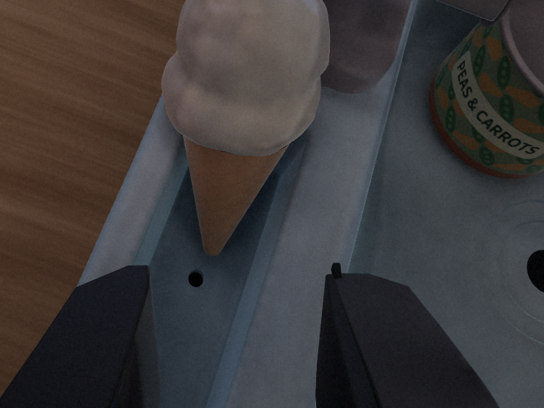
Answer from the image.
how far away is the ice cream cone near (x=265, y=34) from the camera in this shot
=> 12.5 cm
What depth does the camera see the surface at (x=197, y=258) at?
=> 19.5 cm
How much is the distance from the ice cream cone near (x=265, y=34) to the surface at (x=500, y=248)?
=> 15.8 cm
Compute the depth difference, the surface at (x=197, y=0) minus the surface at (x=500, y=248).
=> -10.9 cm
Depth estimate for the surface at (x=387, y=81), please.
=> 18.7 cm
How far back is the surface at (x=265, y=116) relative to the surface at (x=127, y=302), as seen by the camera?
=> 5.5 cm
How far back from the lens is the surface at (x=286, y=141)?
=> 14.6 cm
